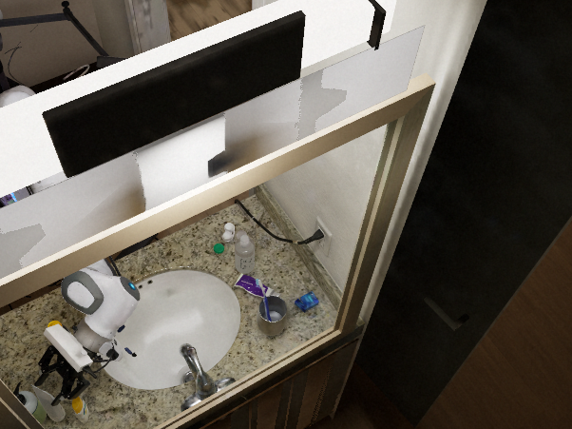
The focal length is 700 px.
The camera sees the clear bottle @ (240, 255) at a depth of 1.98 m.
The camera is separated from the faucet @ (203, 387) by 1.79 m.
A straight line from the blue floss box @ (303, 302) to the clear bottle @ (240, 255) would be 0.23 m long.
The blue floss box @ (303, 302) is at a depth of 2.02 m.
